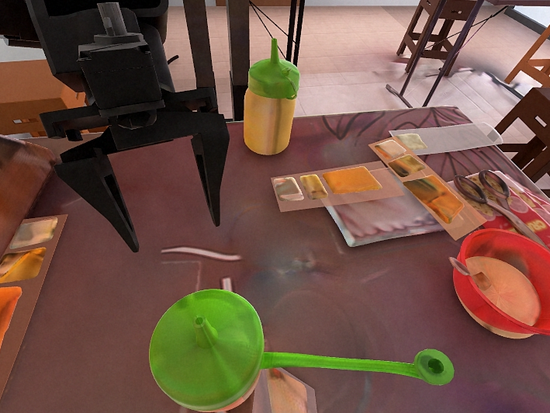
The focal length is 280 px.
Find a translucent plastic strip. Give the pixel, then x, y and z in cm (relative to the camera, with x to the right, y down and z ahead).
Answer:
(487, 137), at (33.3, -10.8, 44.2)

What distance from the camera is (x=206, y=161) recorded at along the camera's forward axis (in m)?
0.198

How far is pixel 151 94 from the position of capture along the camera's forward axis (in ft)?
0.382

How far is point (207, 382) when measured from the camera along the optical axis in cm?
14.4

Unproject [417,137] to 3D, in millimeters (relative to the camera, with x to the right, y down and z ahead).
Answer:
(223, -109, 440)

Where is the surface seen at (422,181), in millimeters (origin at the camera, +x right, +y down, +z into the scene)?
(189, -33, 363)

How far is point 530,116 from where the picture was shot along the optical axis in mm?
1137

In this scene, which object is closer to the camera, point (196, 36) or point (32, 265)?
point (32, 265)

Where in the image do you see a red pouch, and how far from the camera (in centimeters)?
[530, 216], 35.7 centimeters

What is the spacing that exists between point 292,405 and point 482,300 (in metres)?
0.186

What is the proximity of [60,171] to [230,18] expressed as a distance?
614 millimetres

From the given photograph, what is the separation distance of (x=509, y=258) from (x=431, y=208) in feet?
0.294

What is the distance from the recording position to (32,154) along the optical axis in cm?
33.0

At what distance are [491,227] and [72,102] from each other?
47.74 inches

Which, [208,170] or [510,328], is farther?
[510,328]

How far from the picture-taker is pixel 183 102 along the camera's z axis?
0.624 feet

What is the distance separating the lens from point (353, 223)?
33.2 cm

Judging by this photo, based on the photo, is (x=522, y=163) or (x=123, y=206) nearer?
(x=123, y=206)

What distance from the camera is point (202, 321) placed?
138 millimetres
